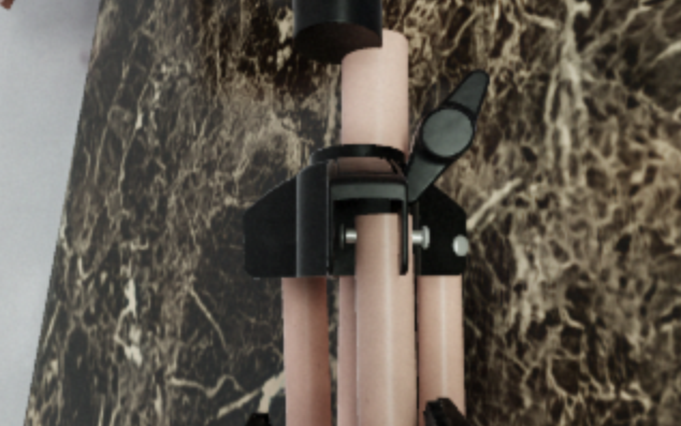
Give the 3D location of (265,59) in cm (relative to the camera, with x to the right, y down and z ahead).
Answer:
(-3.4, -7.0, 21.9)

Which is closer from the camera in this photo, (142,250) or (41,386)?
(142,250)

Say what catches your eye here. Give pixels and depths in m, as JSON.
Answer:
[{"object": "pink music stand", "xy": [340, 209], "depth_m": 0.115}]

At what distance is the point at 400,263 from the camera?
0.099 m

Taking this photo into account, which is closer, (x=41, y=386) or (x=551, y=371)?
(x=551, y=371)

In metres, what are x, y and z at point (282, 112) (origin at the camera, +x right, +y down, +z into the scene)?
(-0.025, -0.044, 0.209)

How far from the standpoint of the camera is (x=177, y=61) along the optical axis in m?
0.258

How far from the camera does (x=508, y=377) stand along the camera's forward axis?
144 mm

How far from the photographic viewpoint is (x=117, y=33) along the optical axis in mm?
298

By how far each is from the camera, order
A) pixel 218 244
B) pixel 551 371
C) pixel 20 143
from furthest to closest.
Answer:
pixel 20 143 > pixel 218 244 > pixel 551 371

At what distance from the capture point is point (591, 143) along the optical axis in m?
0.137

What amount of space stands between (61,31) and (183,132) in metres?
0.166

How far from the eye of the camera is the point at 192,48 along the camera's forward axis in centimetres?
25.2

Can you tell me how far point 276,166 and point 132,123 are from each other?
0.118 m

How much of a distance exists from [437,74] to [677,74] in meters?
0.071

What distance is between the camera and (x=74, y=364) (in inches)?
11.09

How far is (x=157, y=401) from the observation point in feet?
0.772

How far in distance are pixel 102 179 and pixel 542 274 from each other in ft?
0.822
